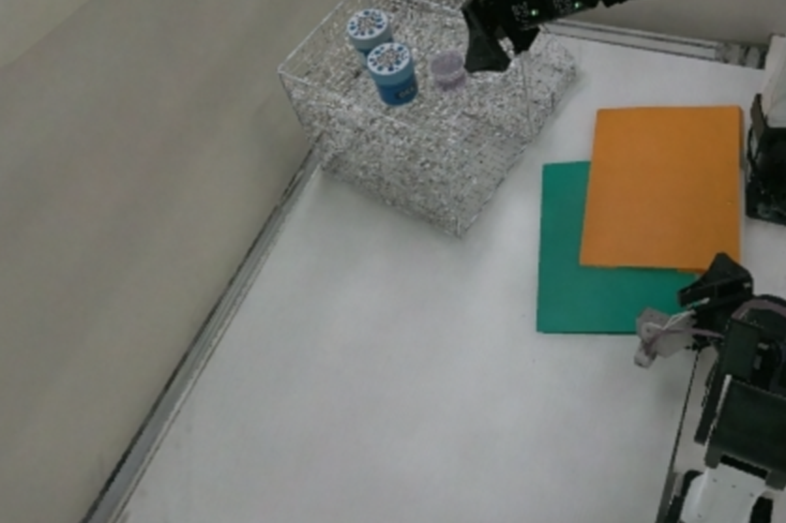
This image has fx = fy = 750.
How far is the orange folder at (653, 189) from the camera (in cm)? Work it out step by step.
Actual span ≈ 24.2 cm
Endpoints: (587, 190), (744, 188)
Apparent span = √((744 - 587)² + (190 - 188)²) = 157 px
Distance from the camera = focal length · actual span / apparent span = 750 · 24.2 / 157 = 115.6 cm
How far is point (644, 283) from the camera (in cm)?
111.9
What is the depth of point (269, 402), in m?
1.122
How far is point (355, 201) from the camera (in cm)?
129.7
